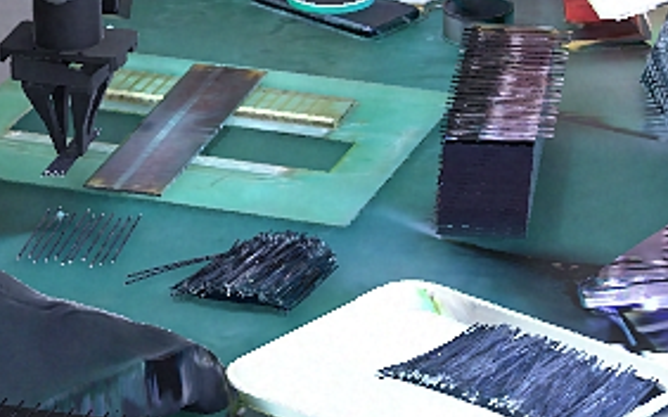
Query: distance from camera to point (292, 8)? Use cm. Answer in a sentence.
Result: Along the camera's viewing axis, point (292, 8) is 351 centimetres out.
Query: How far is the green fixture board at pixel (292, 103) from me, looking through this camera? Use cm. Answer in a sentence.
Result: Measured from the camera, the green fixture board at pixel (292, 103) is 331 centimetres away.
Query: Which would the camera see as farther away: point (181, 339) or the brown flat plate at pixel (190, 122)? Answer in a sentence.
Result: For point (181, 339) versus the brown flat plate at pixel (190, 122), the deeper object is the brown flat plate at pixel (190, 122).
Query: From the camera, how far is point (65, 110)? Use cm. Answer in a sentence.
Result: Relative to the camera, point (65, 110) sits at a depth of 313 centimetres.
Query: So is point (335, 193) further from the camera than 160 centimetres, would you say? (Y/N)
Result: Y.
